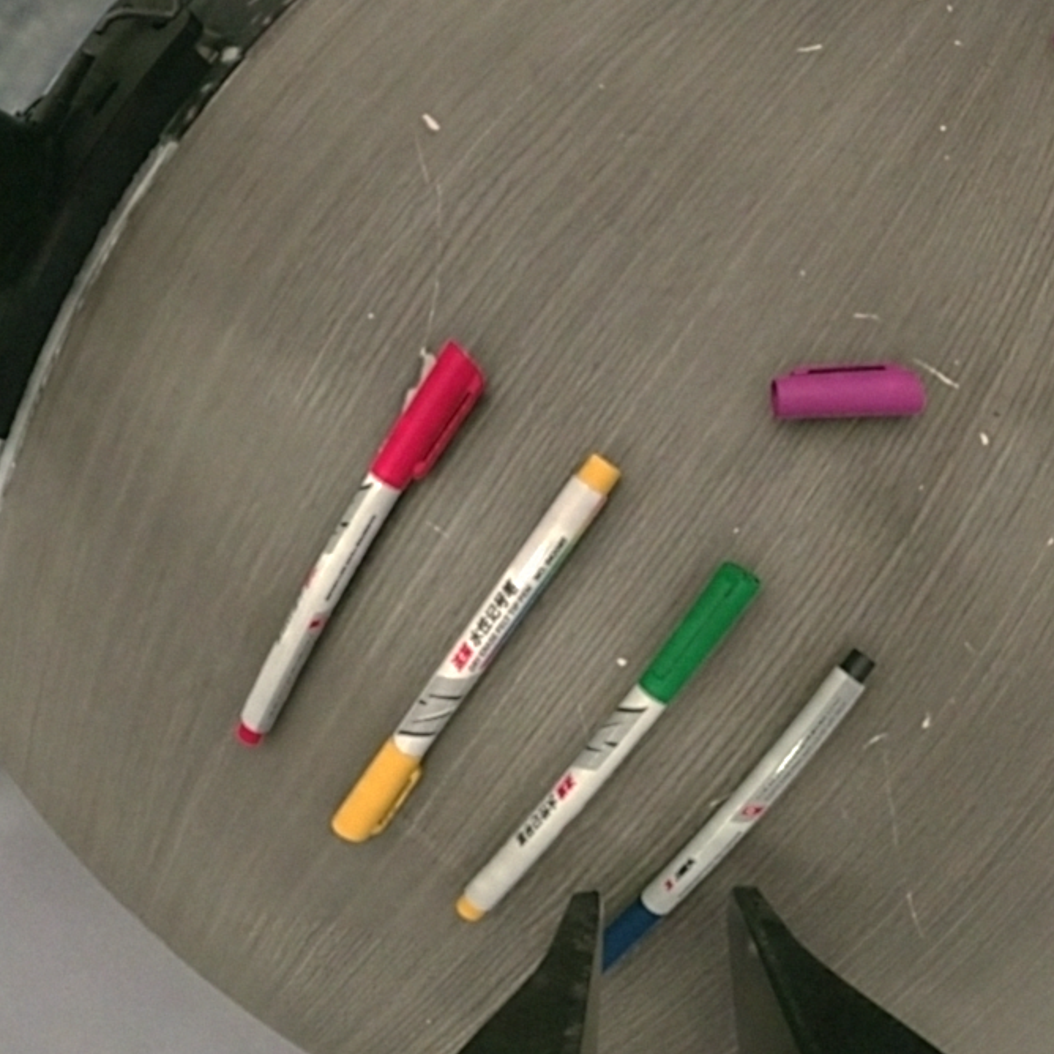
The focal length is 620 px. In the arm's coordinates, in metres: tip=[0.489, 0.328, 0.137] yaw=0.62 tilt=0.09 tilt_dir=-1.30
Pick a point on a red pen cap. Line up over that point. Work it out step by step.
Red pen cap: pixel (398, 463)
Where the gripper would land: (658, 839)
Offset right in the image ≈ -0.070 m
Offset up in the image ≈ 0.113 m
Image right, in the arm's axes = (cos(yaw), sin(yaw)) = (cos(0.62), sin(0.62)) = (0.814, 0.581)
Image up, in the arm's axes = (-sin(yaw), cos(yaw)) = (-0.581, 0.814)
Move = offset right × image right + offset up × image up = -0.070 × (0.814, 0.581) + 0.113 × (-0.581, 0.814) = (-0.123, 0.051) m
New position = tip + move = (0.489, 0.328) + (-0.123, 0.051) = (0.366, 0.379) m
Distance to move = √((-0.123)² + 0.051²) = 0.133 m
Lined up already (within 0.02 m)? 0.133 ≥ 0.02, so no
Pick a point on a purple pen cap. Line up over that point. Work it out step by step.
Purple pen cap: pixel (826, 390)
Where the gripper would land: (658, 839)
Offset right in the image ≈ 0.041 m
Offset up in the image ≈ 0.132 m
Image right, in the arm's axes = (cos(yaw), sin(yaw)) = (cos(0.62), sin(0.62)) = (0.814, 0.581)
Image up, in the arm's axes = (-sin(yaw), cos(yaw)) = (-0.581, 0.814)
Move = offset right × image right + offset up × image up = 0.041 × (0.814, 0.581) + 0.132 × (-0.581, 0.814) = (-0.043, 0.131) m
New position = tip + move = (0.489, 0.328) + (-0.043, 0.131) = (0.446, 0.459) m
Distance to move = √((-0.043)² + 0.131²) = 0.138 m
Lined up already (within 0.02 m)? 0.138 ≥ 0.02, so no
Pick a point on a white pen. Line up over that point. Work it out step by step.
White pen: pixel (822, 702)
Where the gripper would land: (658, 839)
Offset right in the image ≈ 0.044 m
Offset up in the image ≈ 0.048 m
Image right, in the arm's axes = (cos(yaw), sin(yaw)) = (cos(0.62), sin(0.62)) = (0.814, 0.581)
Image up, in the arm's axes = (-sin(yaw), cos(yaw)) = (-0.581, 0.814)
Move = offset right × image right + offset up × image up = 0.044 × (0.814, 0.581) + 0.048 × (-0.581, 0.814) = (0.008, 0.065) m
New position = tip + move = (0.489, 0.328) + (0.008, 0.065) = (0.497, 0.393) m
Distance to move = √(0.008² + 0.065²) = 0.065 m
Lined up already (within 0.02 m)? 0.065 ≥ 0.02, so no
